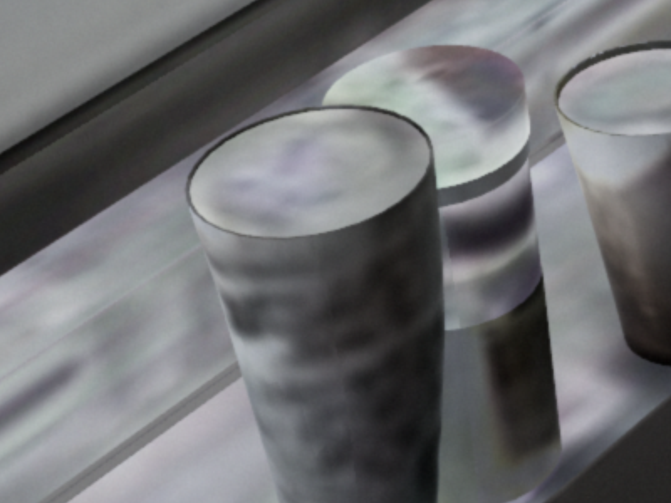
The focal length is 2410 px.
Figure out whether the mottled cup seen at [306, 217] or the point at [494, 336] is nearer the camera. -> The mottled cup seen at [306, 217]
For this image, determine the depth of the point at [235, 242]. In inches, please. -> 26.9 inches
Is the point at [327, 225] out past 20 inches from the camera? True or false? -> True
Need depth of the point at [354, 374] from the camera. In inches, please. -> 27.9 inches
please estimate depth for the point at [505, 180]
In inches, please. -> 30.3 inches
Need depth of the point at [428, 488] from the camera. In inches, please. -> 29.9 inches
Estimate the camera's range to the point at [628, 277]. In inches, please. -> 34.0 inches
